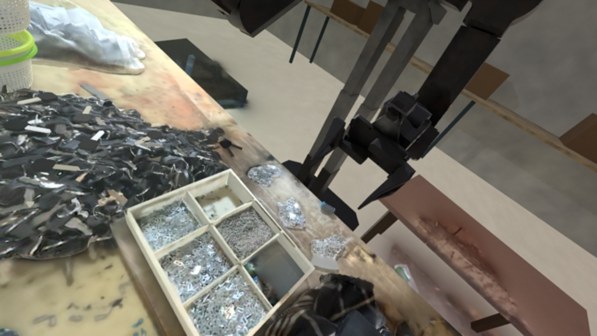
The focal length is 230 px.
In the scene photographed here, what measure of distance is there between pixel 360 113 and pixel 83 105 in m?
0.741

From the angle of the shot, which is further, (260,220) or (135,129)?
(135,129)

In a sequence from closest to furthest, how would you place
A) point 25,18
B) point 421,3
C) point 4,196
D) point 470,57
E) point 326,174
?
1. point 4,196
2. point 25,18
3. point 470,57
4. point 421,3
5. point 326,174

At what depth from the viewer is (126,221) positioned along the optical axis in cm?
32.4

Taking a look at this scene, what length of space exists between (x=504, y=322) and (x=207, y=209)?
176.6 cm

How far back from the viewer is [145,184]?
0.352 meters

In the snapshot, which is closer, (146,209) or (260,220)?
(146,209)

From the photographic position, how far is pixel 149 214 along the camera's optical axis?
1.107 ft

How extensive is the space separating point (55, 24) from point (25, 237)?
66.0 cm

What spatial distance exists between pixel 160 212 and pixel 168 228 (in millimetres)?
33

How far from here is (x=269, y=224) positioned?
384mm

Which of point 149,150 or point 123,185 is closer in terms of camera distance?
point 123,185

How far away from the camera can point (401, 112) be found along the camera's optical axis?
273 millimetres

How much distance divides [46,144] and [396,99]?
0.467 metres

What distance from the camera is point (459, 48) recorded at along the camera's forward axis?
508mm

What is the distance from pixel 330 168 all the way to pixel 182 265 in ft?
2.497

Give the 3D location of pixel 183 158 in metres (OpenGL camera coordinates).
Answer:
(-0.200, 0.017, -0.398)

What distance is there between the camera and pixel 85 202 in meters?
0.294

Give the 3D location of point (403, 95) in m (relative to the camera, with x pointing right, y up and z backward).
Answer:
(0.126, 0.087, -0.276)

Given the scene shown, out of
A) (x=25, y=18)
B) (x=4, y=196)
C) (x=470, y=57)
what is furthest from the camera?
(x=470, y=57)

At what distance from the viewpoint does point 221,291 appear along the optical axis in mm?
290

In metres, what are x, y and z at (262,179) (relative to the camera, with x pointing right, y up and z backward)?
(-0.075, -0.025, -0.479)

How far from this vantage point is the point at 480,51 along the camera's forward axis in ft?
1.610
